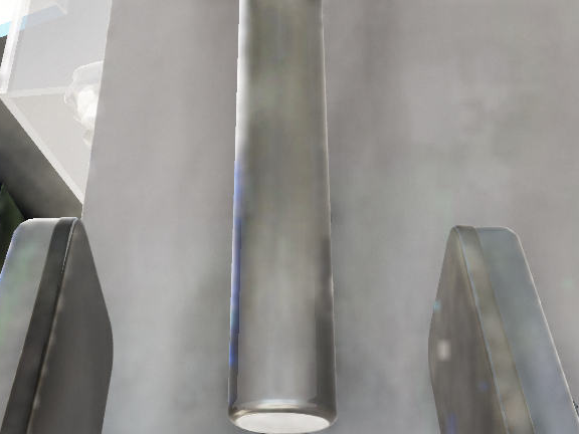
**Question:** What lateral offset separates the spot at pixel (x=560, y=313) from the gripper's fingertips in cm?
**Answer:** Right: 4.2 centimeters.

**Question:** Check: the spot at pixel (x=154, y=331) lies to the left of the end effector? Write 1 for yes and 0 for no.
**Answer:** 1

